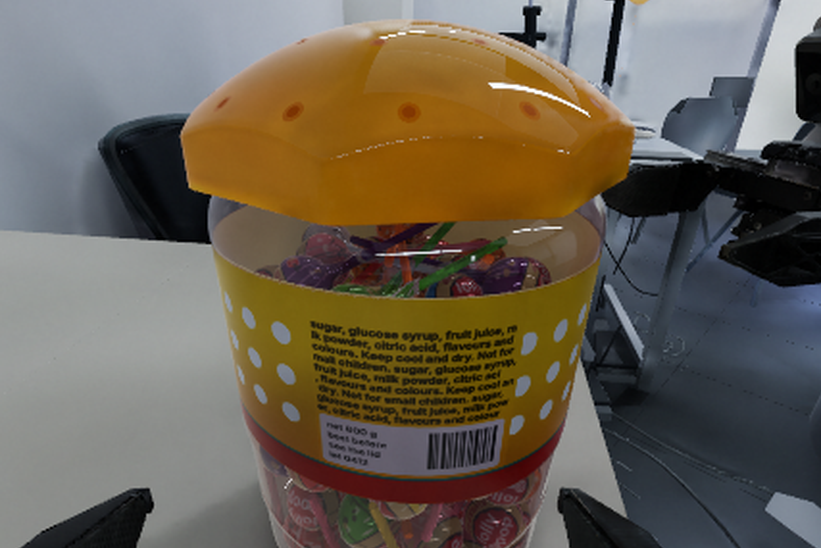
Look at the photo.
In the camera picture, the jaws need to travel toward the surface at x=381, y=100 by going up.
From the fingertips, the distance to the surface at x=441, y=433 comes to 55 millimetres.
In the pointing direction, the distance still to close between the jaws and the surface at x=381, y=100 is 51 millimetres.
Measured sideways from the fingers, the position of the surface at x=381, y=100 is 5 millimetres to the right.
